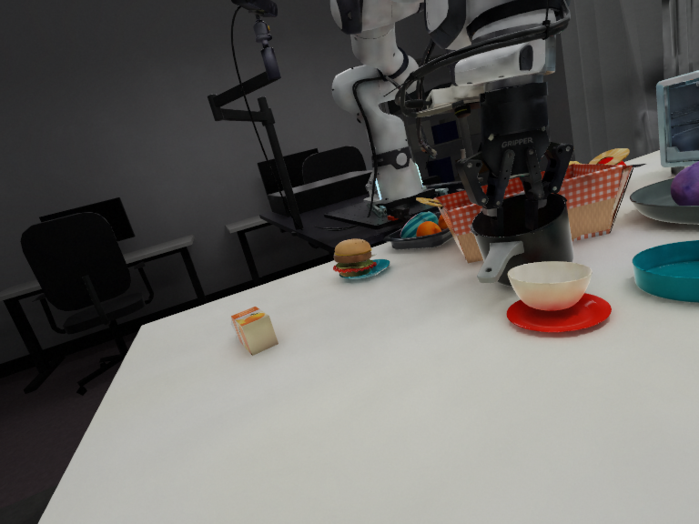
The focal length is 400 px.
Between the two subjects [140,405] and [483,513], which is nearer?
[483,513]

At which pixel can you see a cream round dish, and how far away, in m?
[544,287], 0.386 m

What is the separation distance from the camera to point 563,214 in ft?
1.521

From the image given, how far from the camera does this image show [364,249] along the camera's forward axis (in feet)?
2.335

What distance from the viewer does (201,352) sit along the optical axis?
574 millimetres

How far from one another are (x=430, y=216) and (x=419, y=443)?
27.04 inches

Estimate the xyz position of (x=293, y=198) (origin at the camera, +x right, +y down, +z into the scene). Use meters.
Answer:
(-0.187, -0.211, 1.319)

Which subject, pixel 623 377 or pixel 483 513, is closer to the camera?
pixel 483 513

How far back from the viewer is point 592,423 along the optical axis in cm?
26.3

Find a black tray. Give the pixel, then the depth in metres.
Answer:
(395, 243), 0.855 metres

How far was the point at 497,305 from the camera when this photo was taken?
0.472 meters

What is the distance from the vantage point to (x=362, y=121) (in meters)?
1.145

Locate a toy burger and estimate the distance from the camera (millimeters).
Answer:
(353, 265), 721 millimeters

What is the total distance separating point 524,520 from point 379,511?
0.081 metres

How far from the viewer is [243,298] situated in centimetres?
80.3

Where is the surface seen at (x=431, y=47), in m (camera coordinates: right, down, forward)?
(0.134, -0.349, 0.643)

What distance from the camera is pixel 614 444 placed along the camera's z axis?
24.3 cm

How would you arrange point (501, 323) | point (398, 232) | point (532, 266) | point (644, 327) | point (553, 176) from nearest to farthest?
point (644, 327), point (501, 323), point (532, 266), point (553, 176), point (398, 232)

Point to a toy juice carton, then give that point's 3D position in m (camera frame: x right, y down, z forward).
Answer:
(261,330), at (-0.115, 0.090, 0.517)

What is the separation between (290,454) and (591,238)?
0.551 metres

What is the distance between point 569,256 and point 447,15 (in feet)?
1.055
